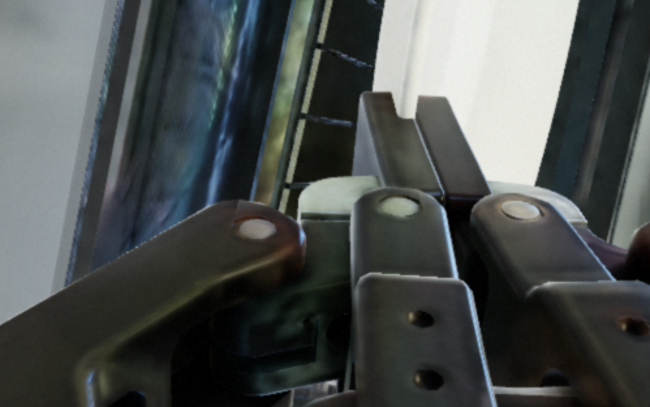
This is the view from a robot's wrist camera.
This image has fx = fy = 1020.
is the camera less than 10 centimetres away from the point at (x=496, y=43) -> No
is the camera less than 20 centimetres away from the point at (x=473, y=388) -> Yes
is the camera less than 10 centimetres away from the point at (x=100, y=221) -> No
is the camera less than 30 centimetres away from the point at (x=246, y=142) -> No
